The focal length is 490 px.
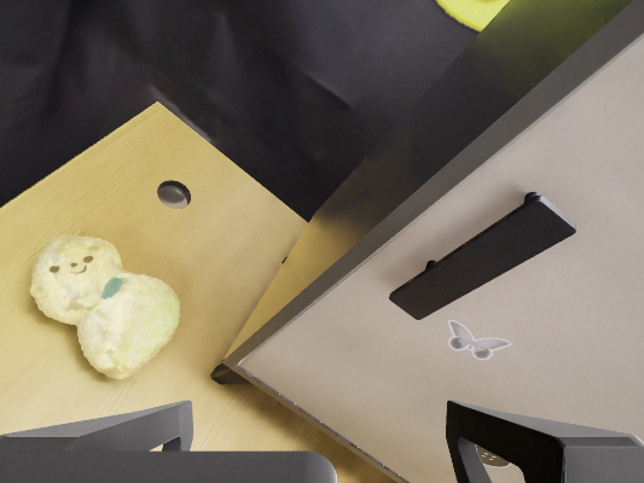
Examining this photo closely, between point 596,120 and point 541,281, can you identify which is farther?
point 541,281

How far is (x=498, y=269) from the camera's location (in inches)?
12.03

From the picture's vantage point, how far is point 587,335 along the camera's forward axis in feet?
1.180

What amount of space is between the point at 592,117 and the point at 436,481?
1.710 ft

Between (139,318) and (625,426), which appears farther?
(139,318)

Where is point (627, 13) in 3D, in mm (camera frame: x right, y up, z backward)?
(138, 102, -220)

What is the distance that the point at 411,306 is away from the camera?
361mm

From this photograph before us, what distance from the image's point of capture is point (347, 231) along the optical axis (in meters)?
0.457

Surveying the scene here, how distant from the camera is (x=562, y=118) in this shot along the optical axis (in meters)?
0.264

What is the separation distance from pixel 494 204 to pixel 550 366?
16.7 centimetres

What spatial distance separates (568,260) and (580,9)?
152 mm

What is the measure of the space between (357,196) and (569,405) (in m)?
0.288

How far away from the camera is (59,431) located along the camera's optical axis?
0.105 meters

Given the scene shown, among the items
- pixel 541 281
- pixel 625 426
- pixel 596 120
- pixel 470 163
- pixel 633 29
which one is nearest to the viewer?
pixel 633 29

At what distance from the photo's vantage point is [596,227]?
29.9cm

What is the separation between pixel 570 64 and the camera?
243 millimetres

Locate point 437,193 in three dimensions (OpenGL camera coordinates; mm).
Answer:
(77, 32, -325)
